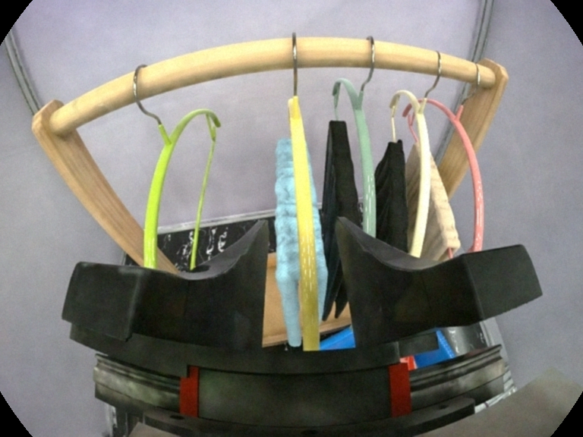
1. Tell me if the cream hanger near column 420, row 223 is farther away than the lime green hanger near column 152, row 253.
yes
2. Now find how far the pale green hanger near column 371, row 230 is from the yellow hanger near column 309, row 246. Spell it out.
seventy-two millimetres
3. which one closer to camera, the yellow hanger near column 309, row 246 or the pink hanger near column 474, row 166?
the yellow hanger
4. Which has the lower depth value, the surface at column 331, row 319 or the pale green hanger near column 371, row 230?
the pale green hanger near column 371, row 230
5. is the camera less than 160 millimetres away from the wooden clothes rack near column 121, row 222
no
